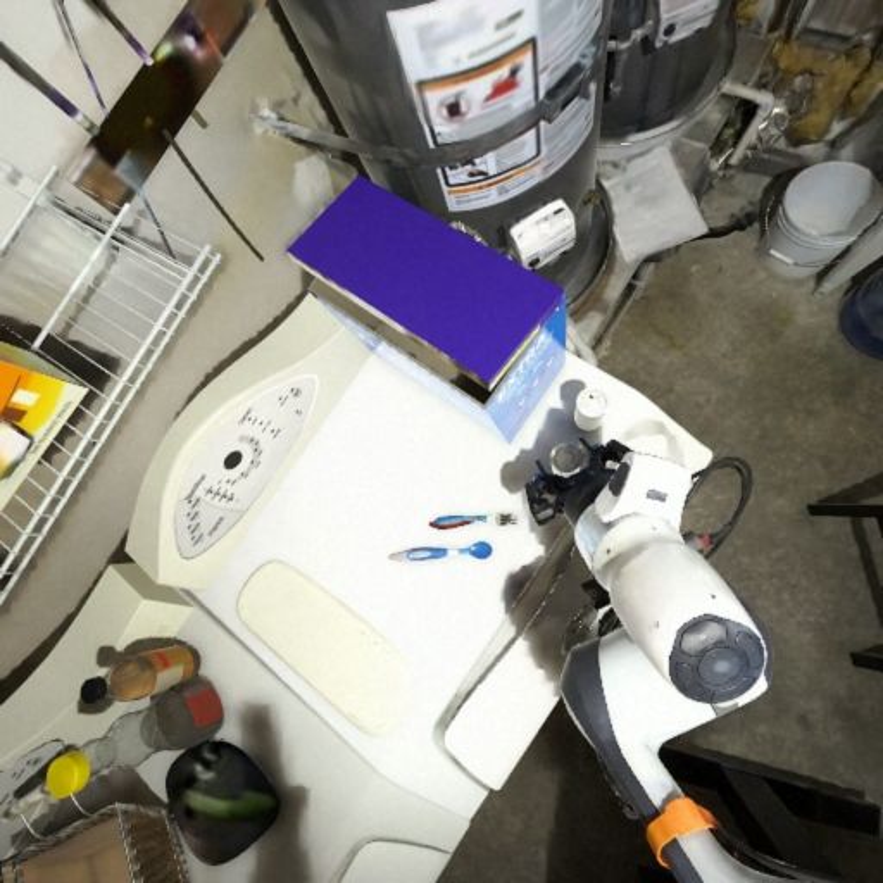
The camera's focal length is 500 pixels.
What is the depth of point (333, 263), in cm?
55.3
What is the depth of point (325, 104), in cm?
103.2
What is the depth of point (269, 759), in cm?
76.4
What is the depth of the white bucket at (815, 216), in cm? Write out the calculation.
Actual span ≈ 23.5 cm
Edges: (786, 186), (844, 247)
Span in the image = √((844 − 786)² + (247 − 186)²) = 84 px
Depth = focal length × actual span / span in the image = 500 × 23.5 / 84 = 139.9 cm
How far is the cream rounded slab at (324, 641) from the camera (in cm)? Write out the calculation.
Actual span ≈ 32.9 cm
Edges: (250, 574), (405, 713)
Span in the image = √((405 − 250)² + (713 − 574)²) = 208 px
Depth = focal length × actual span / span in the image = 500 × 32.9 / 208 = 79.1 cm
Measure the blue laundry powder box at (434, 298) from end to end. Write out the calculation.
Actual span ≈ 37.3 cm
Edges: (315, 219), (555, 379)
Span in the image = √((555 − 315)² + (379 − 219)²) = 288 px
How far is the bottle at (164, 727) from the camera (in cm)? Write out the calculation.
Actual span ≈ 20.4 cm
Edges: (90, 772), (218, 695)
Span in the image = √((218 − 90)² + (772 − 695)²) = 149 px
Depth = focal length × actual span / span in the image = 500 × 20.4 / 149 = 68.5 cm
